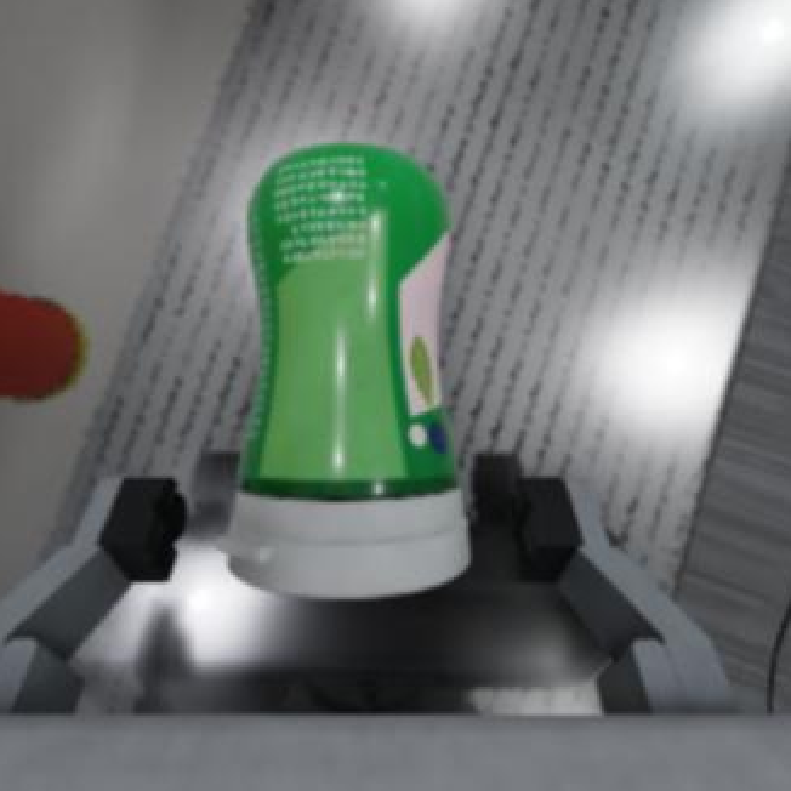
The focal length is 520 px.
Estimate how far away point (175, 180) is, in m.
0.152
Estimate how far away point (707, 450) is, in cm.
14.2
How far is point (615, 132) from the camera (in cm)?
15.1
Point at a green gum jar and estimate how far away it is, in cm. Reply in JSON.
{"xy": [343, 459], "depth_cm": 9.5}
